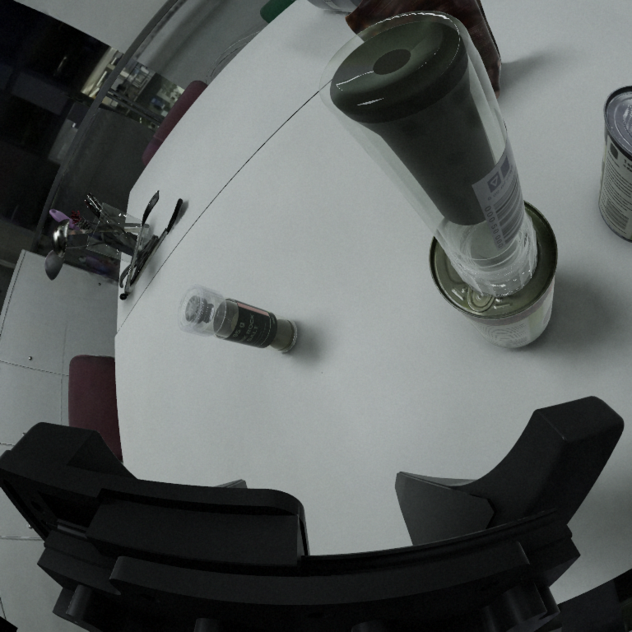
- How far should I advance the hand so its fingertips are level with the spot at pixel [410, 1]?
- 0.175 metres
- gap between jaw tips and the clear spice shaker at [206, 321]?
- 0.190 metres
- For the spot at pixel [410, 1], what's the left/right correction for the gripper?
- Right by 0.089 metres
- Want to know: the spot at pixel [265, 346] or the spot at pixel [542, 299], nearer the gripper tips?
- The spot at pixel [542, 299]
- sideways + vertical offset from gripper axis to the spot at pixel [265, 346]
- Left by 0.054 metres, down by 0.025 metres
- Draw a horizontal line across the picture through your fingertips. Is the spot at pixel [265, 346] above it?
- Yes
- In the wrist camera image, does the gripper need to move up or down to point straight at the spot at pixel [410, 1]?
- Up
